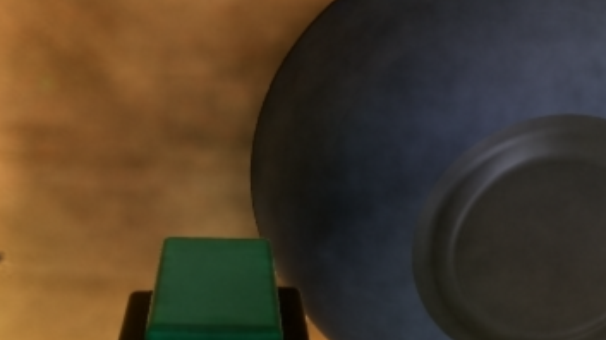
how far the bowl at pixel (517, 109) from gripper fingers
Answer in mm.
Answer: Distance is 101 mm.
